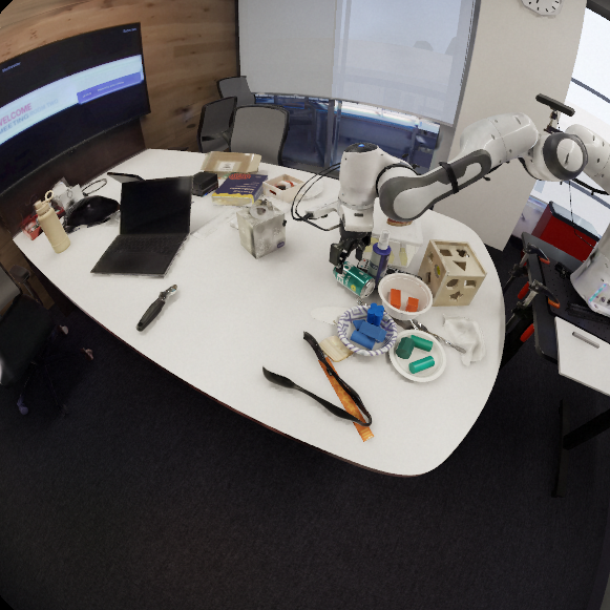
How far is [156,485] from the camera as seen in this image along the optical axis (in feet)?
3.484

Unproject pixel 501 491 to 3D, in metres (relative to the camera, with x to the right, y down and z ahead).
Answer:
(0.961, 0.925, 1.012)

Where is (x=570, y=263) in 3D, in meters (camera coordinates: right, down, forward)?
(0.994, -0.158, 0.775)

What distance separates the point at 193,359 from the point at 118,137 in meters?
1.863

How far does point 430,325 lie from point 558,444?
139.4cm

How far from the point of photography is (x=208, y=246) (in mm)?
974

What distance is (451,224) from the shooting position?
1114 millimetres

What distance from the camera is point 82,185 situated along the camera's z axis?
4.763 ft

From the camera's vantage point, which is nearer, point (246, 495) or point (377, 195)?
point (377, 195)

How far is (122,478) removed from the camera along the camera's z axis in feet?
3.467

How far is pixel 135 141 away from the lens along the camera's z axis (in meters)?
1.676

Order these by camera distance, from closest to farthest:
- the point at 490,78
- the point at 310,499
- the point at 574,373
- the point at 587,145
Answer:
the point at 587,145
the point at 574,373
the point at 310,499
the point at 490,78

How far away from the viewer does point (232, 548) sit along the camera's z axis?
908mm

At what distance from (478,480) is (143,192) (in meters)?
1.964

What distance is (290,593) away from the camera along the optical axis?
78.1 cm

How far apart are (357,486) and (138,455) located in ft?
3.441

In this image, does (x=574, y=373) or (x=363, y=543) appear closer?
(x=574, y=373)
